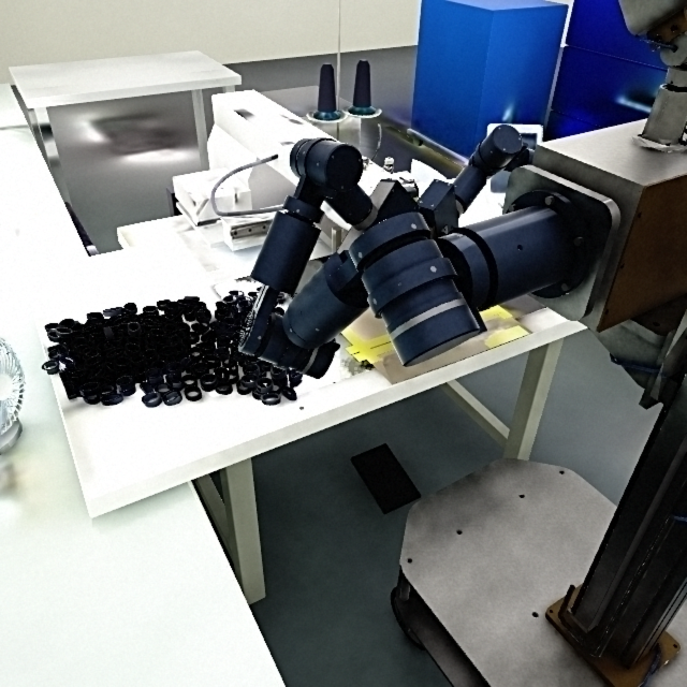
Q: How far off is the spot at [112, 380] from whoever took this picture?
a: 0.62 m b: 1.18 m c: 2.21 m
A: b
Q: Range to the spot at [398, 317]?
a: 0.64 m b: 0.38 m
A: a
Q: I'm wondering how far the spot at [263, 120] is from the spot at [398, 317].
a: 3.69 m b: 1.25 m c: 2.15 m d: 6.33 m
A: b
Q: Tell me how far into the scene the spot at [484, 342] sits, measured from the camera.
a: 0.80 m b: 1.33 m c: 2.19 m d: 0.48 m
A: b
Q: Work out how far the spot at [251, 201] is from the camera's viewpoint.
a: 1.77 m b: 3.13 m c: 1.00 m
A: a
